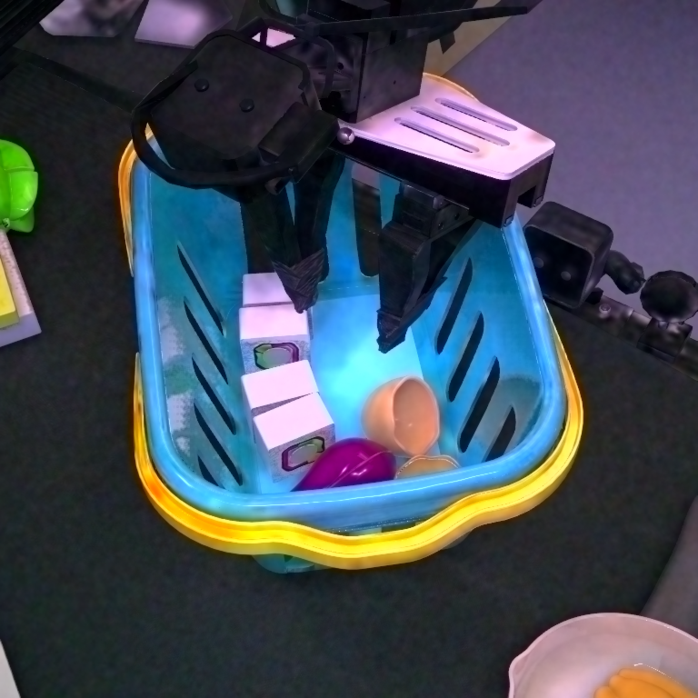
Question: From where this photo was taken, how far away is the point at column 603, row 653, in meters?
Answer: 0.603 m

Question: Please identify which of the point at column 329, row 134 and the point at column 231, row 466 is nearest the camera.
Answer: The point at column 329, row 134

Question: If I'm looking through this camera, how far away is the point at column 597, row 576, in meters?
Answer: 0.635 m

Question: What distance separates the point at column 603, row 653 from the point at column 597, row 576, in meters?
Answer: 0.045 m

